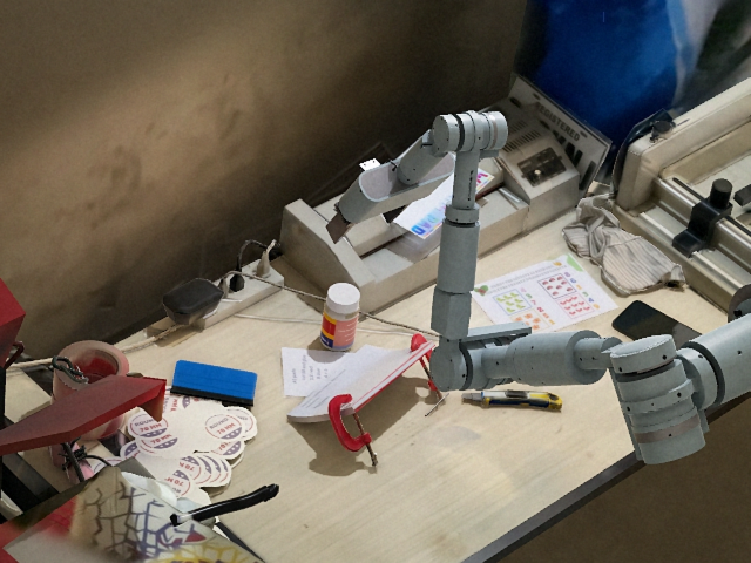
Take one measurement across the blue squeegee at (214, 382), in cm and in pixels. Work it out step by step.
Real span ≈ 13.2 cm
Opposite edges: (173, 376), (255, 389)
Span in the image = √((255 − 173)² + (389 − 376)²) = 83 px
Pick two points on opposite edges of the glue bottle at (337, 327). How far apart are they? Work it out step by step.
Real span ≈ 5.7 cm
Opposite edges: (321, 325), (356, 330)
Span in the image = √((356 − 321)² + (330 − 325)²) = 35 px
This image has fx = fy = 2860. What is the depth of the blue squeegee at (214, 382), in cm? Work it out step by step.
Depth = focal length × real span ÷ span in the image = 2860 × 13.2 ÷ 83 = 454.8 cm
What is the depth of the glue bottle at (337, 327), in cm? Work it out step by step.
Depth = focal length × real span ÷ span in the image = 2860 × 5.7 ÷ 35 = 465.8 cm
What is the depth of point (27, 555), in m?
4.000
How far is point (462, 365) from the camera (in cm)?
398.8
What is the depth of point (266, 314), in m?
4.690
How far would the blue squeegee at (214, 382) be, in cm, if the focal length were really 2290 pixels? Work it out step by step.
Depth = focal length × real span ÷ span in the image = 2290 × 13.2 ÷ 83 = 364.2 cm
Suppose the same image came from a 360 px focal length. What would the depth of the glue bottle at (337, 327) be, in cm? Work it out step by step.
Depth = focal length × real span ÷ span in the image = 360 × 5.7 ÷ 35 = 58.6 cm
